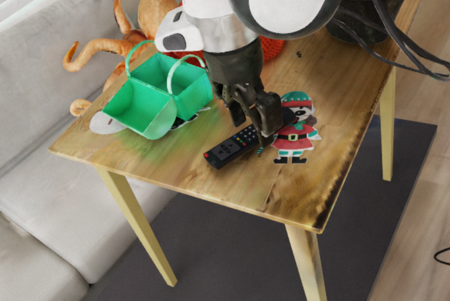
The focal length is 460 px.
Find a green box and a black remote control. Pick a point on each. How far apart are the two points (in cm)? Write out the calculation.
Green box: at (146, 104), depth ≈ 80.4 cm
Black remote control: at (245, 138), depth ≈ 68.0 cm
Gap across the image ≈ 17.6 cm
Depth gap = 80.4 - 68.0 = 12.4 cm
Total distance = √(gap across the image² + depth gap²) = √(17.6² + 12.4²) = 21.5 cm
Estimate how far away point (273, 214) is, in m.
0.591
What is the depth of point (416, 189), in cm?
169.3
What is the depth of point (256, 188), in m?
0.629
